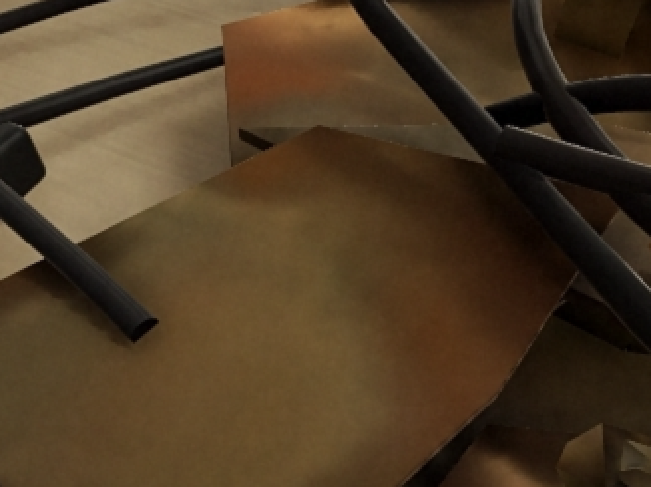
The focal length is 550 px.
* **farther from viewpoint the spot at pixel x=357, y=130 vs the spot at pixel x=460, y=338:** the spot at pixel x=357, y=130
* **range to the spot at pixel x=112, y=307:** 97 mm
* **the spot at pixel x=504, y=336 depth value:** 86 mm
* **the spot at pixel x=490, y=205 distance from lens:** 103 mm
* **the spot at pixel x=405, y=412 depth (from camera):** 80 mm
* **viewer distance to the spot at pixel x=480, y=344:** 85 mm
